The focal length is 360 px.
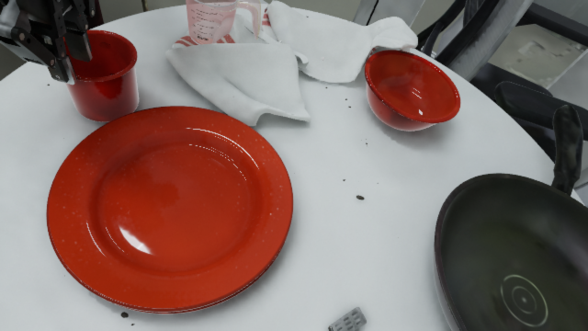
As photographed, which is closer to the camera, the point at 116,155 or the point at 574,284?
the point at 116,155

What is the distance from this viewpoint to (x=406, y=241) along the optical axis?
473 millimetres

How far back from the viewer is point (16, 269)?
350 millimetres

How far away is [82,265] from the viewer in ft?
1.10

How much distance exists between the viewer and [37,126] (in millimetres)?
444

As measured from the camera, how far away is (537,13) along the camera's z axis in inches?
41.87

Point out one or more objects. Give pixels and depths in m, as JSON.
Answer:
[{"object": "red plate", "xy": [171, 235], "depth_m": 0.390}, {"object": "red bowl", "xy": [393, 99], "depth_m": 0.628}]

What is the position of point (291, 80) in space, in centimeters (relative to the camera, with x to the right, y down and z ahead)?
(-0.4, -13.3, 55.7)

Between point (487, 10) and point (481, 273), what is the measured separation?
0.64m

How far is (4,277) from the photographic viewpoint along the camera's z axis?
1.128 ft

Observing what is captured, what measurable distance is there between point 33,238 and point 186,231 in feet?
0.50

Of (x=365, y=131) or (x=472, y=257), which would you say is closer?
(x=472, y=257)

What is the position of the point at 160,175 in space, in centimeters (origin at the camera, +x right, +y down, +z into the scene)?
(-16.0, 1.2, 42.9)

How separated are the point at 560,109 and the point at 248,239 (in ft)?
1.74

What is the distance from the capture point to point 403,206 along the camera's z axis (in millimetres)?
505

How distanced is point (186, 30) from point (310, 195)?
36.7cm

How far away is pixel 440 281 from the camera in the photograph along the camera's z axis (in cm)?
38.4

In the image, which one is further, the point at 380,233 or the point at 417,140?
the point at 417,140
